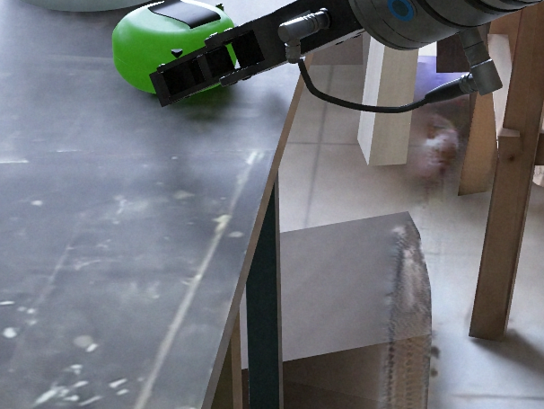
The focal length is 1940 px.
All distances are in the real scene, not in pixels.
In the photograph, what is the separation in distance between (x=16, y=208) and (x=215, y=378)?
160mm

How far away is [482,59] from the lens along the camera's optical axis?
0.832 metres

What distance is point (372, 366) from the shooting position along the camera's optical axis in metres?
2.260

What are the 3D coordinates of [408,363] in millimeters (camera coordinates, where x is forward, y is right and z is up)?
(2275, 160, -186)

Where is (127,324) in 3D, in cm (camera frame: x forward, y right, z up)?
(79.7, -5.9, -4.9)

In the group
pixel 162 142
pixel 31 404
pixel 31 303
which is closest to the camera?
pixel 31 404

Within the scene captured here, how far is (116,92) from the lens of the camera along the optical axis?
1001mm

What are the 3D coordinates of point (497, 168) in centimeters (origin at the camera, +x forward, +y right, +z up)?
(238.9, 27.8, 4.4)

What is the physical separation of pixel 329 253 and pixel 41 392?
168.2 cm

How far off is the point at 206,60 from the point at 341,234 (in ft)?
5.139

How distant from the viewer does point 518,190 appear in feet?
7.836

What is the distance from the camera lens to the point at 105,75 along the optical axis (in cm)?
101.9

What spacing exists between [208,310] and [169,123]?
0.182m

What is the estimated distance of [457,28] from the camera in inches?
32.28

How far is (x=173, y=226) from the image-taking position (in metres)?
0.871

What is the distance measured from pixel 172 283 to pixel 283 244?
162.6cm

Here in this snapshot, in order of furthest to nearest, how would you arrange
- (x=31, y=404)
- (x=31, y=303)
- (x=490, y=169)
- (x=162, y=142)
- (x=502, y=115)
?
(x=490, y=169) > (x=502, y=115) > (x=162, y=142) > (x=31, y=303) > (x=31, y=404)

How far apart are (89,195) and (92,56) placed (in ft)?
0.531

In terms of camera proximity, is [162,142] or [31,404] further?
[162,142]

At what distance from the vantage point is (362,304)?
232.0cm

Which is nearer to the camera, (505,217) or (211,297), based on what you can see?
(211,297)

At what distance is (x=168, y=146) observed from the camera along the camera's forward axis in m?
0.943

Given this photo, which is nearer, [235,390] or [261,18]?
[261,18]
